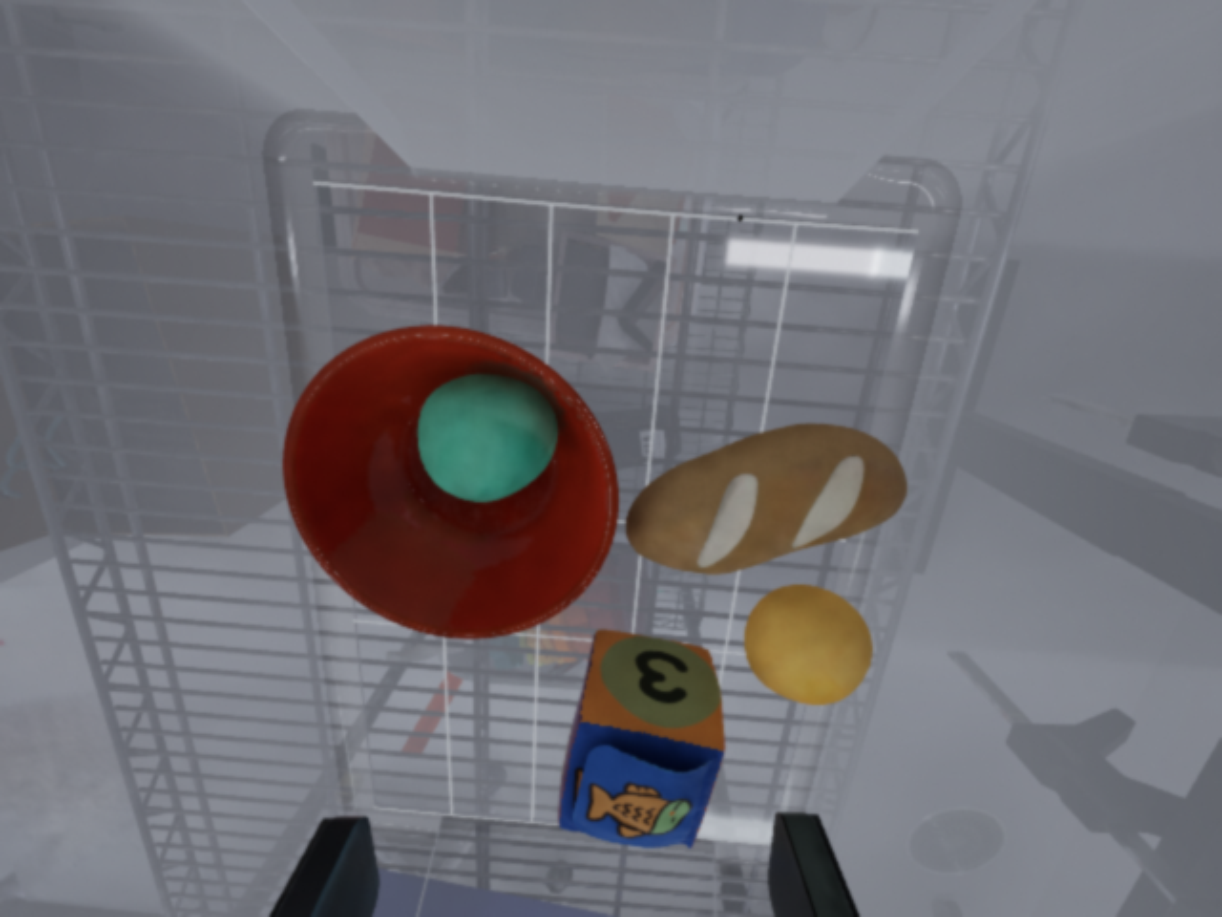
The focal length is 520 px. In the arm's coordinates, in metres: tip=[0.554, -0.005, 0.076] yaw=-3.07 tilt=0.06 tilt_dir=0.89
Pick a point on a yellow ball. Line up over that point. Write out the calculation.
Yellow ball: pixel (779, 635)
Going straight down, the gripper lands at: (608, 516)
Offset right in the picture ≈ 0.088 m
Offset up in the picture ≈ -0.068 m
Picture right, in the arm's axes = (cos(yaw), sin(yaw)) = (cos(-3.07), sin(-3.07)) = (-0.997, -0.072)
Picture up, in the arm's axes = (-sin(yaw), cos(yaw)) = (0.072, -0.997)
Move = offset right × picture right + offset up × picture up = 0.088 × (-0.997, -0.072) + (-0.068) × (0.072, -0.997) = (-0.093, 0.061) m
Goal = tip + move = (0.554, -0.005) + (-0.093, 0.061) = (0.461, 0.056) m
Length of the move = √((-0.093)² + 0.061²) = 0.111 m
Already lined up (within 0.02 m)? 0.111 ≥ 0.02, so no
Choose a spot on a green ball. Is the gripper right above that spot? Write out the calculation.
Green ball: pixel (482, 446)
Going straight down, the gripper lands at: (608, 516)
Offset right in the picture ≈ -0.054 m
Offset up in the picture ≈ 0.037 m
Picture right, in the arm's axes = (cos(yaw), sin(yaw)) = (cos(-3.07), sin(-3.07)) = (-0.997, -0.072)
Picture up, in the arm's axes = (-sin(yaw), cos(yaw)) = (0.072, -0.997)
Move = offset right × picture right + offset up × picture up = -0.054 × (-0.997, -0.072) + 0.037 × (0.072, -0.997) = (0.057, -0.033) m
Goal = tip + move = (0.554, -0.005) + (0.057, -0.033) = (0.611, -0.038) m
Length of the move = √(0.057² + (-0.033)²) = 0.066 m
Lined up (within 0.02 m)? 0.066 ≥ 0.02, so no
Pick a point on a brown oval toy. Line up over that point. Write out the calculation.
Brown oval toy: pixel (778, 514)
Going straight down, the gripper lands at: (608, 516)
Offset right in the picture ≈ 0.079 m
Offset up in the picture ≈ 0.001 m
Picture right, in the arm's axes = (cos(yaw), sin(yaw)) = (cos(-3.07), sin(-3.07)) = (-0.997, -0.072)
Picture up, in the arm's axes = (-sin(yaw), cos(yaw)) = (0.072, -0.997)
Move = offset right × picture right + offset up × picture up = 0.079 × (-0.997, -0.072) + 0.001 × (0.072, -0.997) = (-0.079, -0.007) m
Goal = tip + move = (0.554, -0.005) + (-0.079, -0.007) = (0.475, -0.012) m
Length of the move = √((-0.079)² + (-0.007)²) = 0.079 m
Already lined up (within 0.02 m)? 0.079 ≥ 0.02, so no
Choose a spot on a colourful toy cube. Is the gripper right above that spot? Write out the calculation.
Colourful toy cube: pixel (638, 690)
Going straight down, the gripper lands at: (608, 516)
Offset right in the picture ≈ 0.016 m
Offset up in the picture ≈ -0.101 m
Picture right, in the arm's axes = (cos(yaw), sin(yaw)) = (cos(-3.07), sin(-3.07)) = (-0.997, -0.072)
Picture up, in the arm's axes = (-sin(yaw), cos(yaw)) = (0.072, -0.997)
Move = offset right × picture right + offset up × picture up = 0.016 × (-0.997, -0.072) + (-0.101) × (0.072, -0.997) = (-0.023, 0.100) m
Goal = tip + move = (0.554, -0.005) + (-0.023, 0.100) = (0.531, 0.095) m
Length of the move = √((-0.023)² + 0.100²) = 0.103 m
Lined up (within 0.02 m)? 0.103 ≥ 0.02, so no
